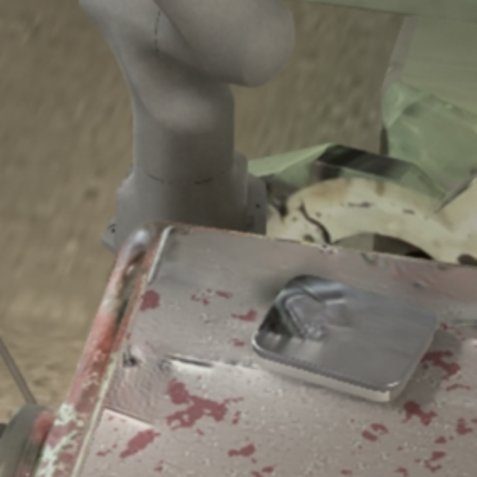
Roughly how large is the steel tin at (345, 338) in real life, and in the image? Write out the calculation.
Real size ~ 15.1 cm
Edges: (266, 315), (420, 360)
Size in pixels = sqrt((420 - 266)**2 + (360 - 315)**2) = 160 px
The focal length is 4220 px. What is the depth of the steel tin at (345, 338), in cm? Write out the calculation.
Depth = focal length * real size / size in pixels = 4220 * 15.1 / 160 = 398.3 cm
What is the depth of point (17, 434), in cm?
394.6
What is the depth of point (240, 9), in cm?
443.3
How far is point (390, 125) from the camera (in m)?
5.539
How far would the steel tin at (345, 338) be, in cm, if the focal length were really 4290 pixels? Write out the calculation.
Depth = focal length * real size / size in pixels = 4290 * 15.1 / 160 = 404.9 cm
